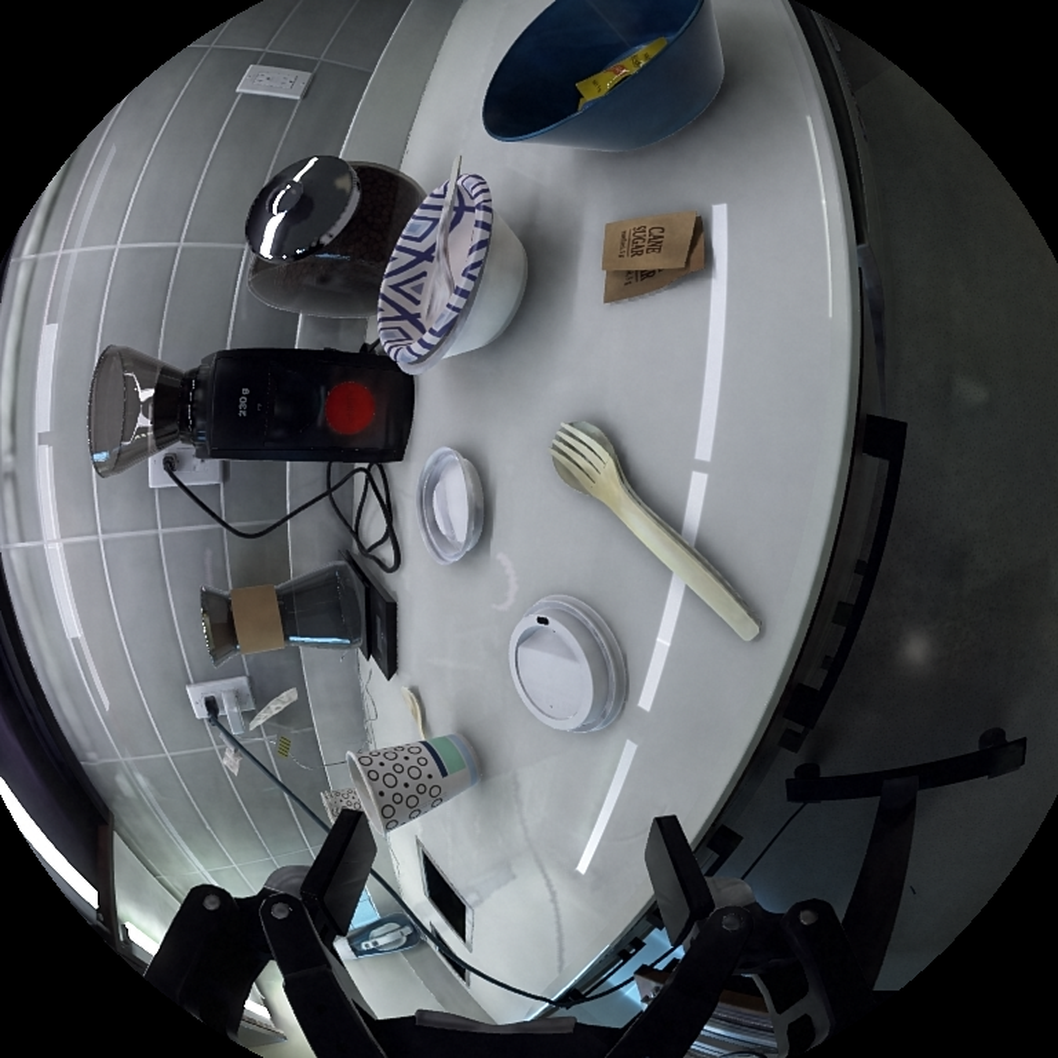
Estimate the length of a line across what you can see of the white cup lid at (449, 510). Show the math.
Real size ≈ 9.3 cm
Opposite edges: (449, 449), (449, 563)
Apparent size = 563 − 449 = 114 px
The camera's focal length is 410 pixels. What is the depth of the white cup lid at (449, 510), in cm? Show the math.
Depth = focal length × real size / apparent size = 410 × 9.3 / 114 = 33.4 cm
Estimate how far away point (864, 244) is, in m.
0.121
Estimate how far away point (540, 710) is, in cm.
24.6
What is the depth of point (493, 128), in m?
0.167
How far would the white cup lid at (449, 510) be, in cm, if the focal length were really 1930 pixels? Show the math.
Depth = focal length × real size / apparent size = 1930 × 9.3 / 114 = 157.4 cm
